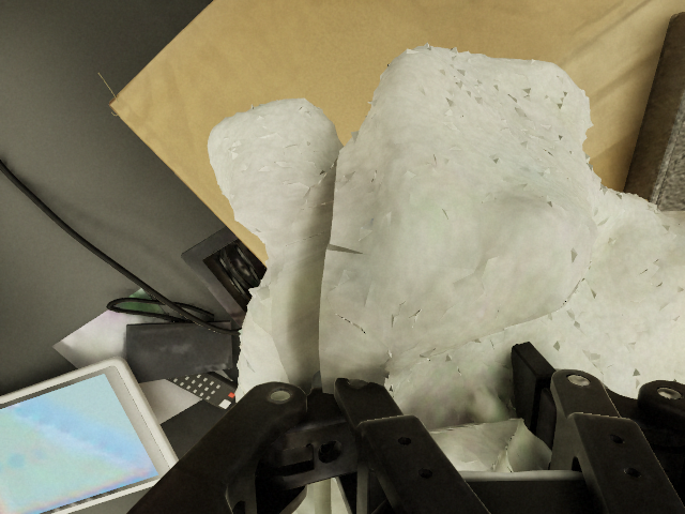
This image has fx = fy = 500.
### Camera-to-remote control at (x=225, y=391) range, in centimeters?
Its depth is about 69.3 cm.

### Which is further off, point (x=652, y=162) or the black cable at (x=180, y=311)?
The black cable at (x=180, y=311), I'd say.

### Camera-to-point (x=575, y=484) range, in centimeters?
Looks like 8.9 cm.

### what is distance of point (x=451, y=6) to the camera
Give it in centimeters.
27.9 cm, roughly.

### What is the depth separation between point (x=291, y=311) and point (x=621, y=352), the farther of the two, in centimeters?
3.1 cm farther.

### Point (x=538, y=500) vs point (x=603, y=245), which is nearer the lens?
Point (x=538, y=500) is closest.

